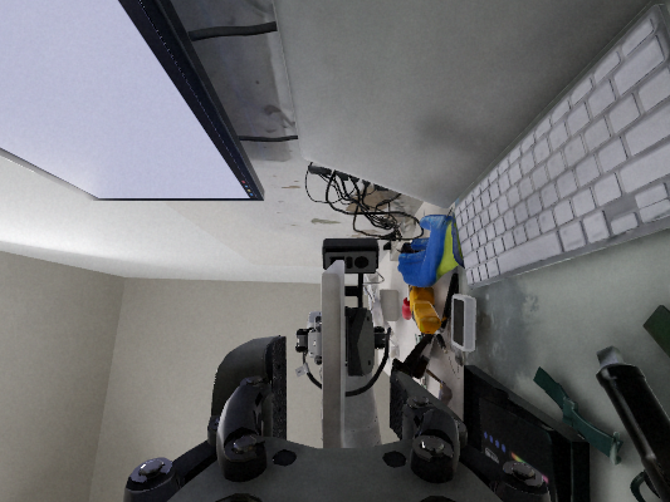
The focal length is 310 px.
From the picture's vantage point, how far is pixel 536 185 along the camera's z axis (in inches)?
10.33

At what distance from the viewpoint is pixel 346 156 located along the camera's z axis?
1.505 ft

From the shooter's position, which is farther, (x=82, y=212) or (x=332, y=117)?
(x=82, y=212)

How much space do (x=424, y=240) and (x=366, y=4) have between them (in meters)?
0.434

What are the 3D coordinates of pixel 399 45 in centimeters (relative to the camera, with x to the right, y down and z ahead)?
(5.4, -17.0, 26.2)

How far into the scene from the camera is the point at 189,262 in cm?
162.0

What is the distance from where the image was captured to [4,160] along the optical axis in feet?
1.963

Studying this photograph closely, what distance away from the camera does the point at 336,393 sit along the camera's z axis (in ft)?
0.445

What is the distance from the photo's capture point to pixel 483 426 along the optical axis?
0.325 m

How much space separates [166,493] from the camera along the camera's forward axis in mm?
69

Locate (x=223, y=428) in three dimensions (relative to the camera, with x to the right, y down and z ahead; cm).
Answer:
(-2.7, 4.4, 7.5)

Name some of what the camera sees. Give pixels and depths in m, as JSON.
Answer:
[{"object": "white keyboard", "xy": [567, 168], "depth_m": 0.228}, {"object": "blue glove", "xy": [440, 239], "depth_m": 0.482}]

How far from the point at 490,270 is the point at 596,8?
23.2cm

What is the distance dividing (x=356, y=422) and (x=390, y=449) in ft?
1.500

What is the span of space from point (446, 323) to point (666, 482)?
39.3 cm

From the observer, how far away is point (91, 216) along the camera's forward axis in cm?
91.5

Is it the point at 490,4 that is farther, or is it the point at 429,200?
the point at 429,200

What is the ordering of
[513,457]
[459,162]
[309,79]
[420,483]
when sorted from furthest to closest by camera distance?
1. [459,162]
2. [309,79]
3. [513,457]
4. [420,483]
